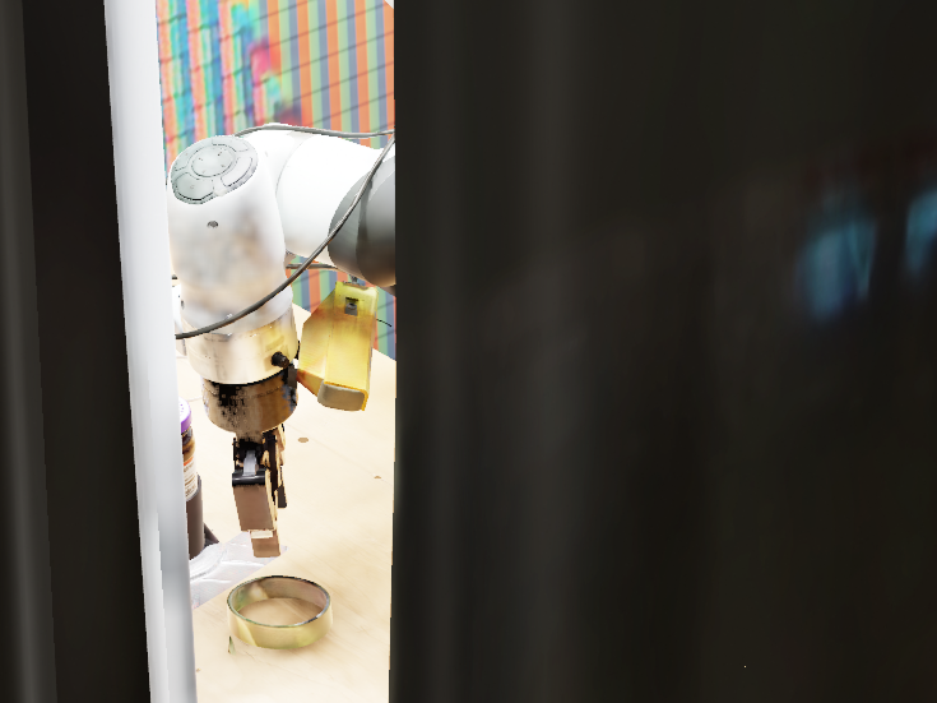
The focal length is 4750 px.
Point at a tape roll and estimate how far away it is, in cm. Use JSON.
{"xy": [270, 588], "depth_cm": 384.9}
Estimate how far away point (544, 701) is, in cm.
322.7
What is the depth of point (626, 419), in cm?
319.1
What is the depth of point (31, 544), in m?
2.99
